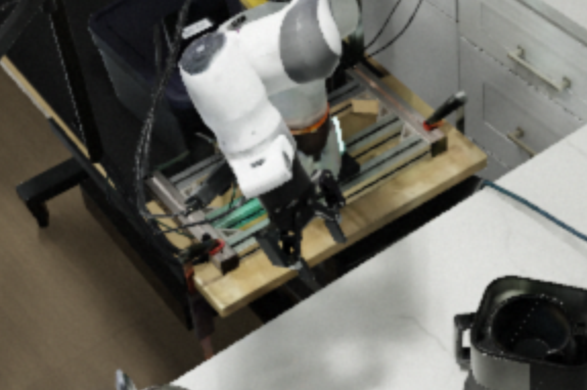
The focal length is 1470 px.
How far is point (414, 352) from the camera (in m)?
2.248
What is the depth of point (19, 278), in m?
3.737
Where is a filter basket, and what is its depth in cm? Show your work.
Position in the image: (506, 317)
Endpoints: (487, 327), (572, 327)
Size in pixels = 572 - 487 = 85 px
Real size ≈ 11.5 cm
Distance = focal length × real size / size in pixels = 1470 × 11.5 / 85 = 198.9 cm
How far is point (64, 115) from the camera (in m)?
2.986
